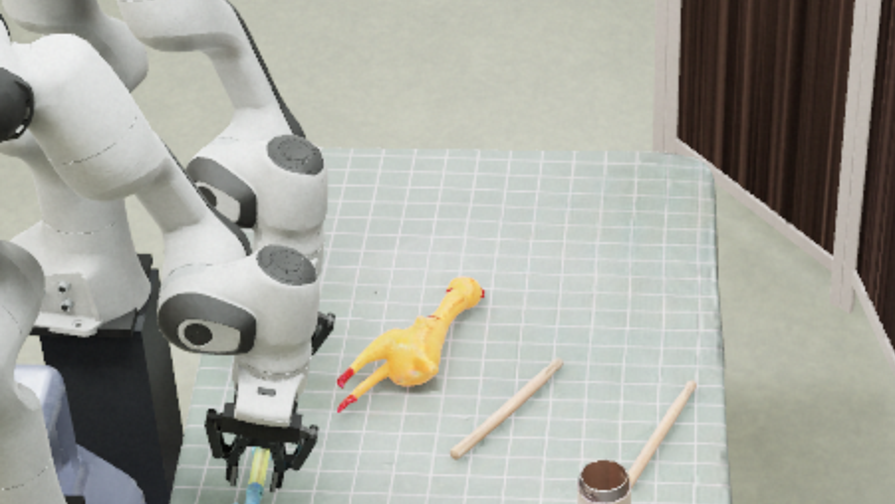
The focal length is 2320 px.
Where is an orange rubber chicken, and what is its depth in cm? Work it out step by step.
Location: (421, 356)
Endpoints: (394, 329), (430, 376)
Size in the image = √((430 - 394)² + (376 - 329)²) = 59 px
True size ≈ 8.0 cm
Depth = focal length · true size / size in the image = 2320 · 8.0 / 59 = 314.6 cm
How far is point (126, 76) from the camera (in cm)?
298.1
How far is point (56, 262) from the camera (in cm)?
308.7
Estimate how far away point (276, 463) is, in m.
2.803
